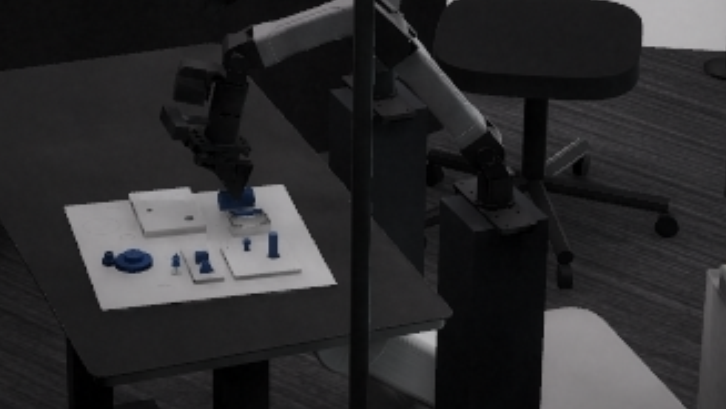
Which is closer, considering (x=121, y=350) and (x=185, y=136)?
(x=121, y=350)

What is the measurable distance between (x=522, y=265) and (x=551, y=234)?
1380 millimetres

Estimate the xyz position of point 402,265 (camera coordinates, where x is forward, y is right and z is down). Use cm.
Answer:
(446.3, 6.6, 10.0)

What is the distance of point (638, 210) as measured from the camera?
6.36 meters

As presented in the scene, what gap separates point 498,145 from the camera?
180.21 inches

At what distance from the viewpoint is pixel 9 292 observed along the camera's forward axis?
595.2cm

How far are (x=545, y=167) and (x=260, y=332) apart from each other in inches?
81.00

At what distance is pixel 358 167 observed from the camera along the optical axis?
10.391 feet

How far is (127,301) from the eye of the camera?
14.191ft

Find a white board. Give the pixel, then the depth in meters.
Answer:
(294, 267), 4.417 meters

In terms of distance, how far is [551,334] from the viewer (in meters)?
5.34

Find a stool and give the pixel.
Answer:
(496, 43)

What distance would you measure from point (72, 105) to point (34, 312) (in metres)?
0.96

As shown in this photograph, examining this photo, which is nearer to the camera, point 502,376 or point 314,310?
point 314,310

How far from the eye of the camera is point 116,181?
15.543 ft

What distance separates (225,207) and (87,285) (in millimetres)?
332

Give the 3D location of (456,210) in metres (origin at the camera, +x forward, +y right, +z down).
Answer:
(4.656, 0.160, 0.009)

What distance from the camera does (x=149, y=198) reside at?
182.26 inches

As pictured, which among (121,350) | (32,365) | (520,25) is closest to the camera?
(121,350)
